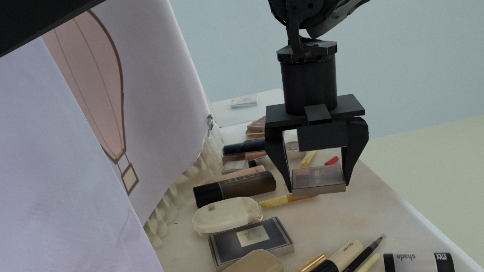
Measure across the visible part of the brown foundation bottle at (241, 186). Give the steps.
Actual size ≈ 8.4 cm
Edges: (221, 192), (275, 179)
Size in pixels = √((275 - 221)² + (192 - 179)²) = 56 px
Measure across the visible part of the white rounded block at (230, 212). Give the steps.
Actual size ≈ 9.1 cm
Edges: (193, 224), (258, 205)
Size in pixels = √((258 - 193)² + (224 - 205)²) = 68 px
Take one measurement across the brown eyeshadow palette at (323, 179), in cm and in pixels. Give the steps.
Actual size ≈ 6.2 cm
Edges: (291, 183), (343, 177)
Size in pixels = √((343 - 291)² + (183 - 177)²) = 52 px
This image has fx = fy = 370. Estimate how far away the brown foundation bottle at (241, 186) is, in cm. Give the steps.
Distance from the camera = focal length × actual size / size in pixels = 370 × 8.4 / 56 = 55.5 cm
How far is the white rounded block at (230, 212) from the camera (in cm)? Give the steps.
Distance from the camera = focal length × actual size / size in pixels = 370 × 9.1 / 68 = 49.5 cm
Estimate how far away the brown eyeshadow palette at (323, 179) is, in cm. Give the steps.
Distance from the camera = focal length × actual size / size in pixels = 370 × 6.2 / 52 = 44.1 cm
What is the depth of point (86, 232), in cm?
24.9
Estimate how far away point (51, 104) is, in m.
0.215
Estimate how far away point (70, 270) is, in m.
0.248
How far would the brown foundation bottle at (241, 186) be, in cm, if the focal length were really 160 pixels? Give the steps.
Distance from the camera = focal length × actual size / size in pixels = 160 × 8.4 / 56 = 24.0 cm
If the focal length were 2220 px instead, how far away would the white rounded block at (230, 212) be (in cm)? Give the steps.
Distance from the camera = focal length × actual size / size in pixels = 2220 × 9.1 / 68 = 297.1 cm
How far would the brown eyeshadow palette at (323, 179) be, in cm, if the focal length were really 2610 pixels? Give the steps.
Distance from the camera = focal length × actual size / size in pixels = 2610 × 6.2 / 52 = 311.2 cm
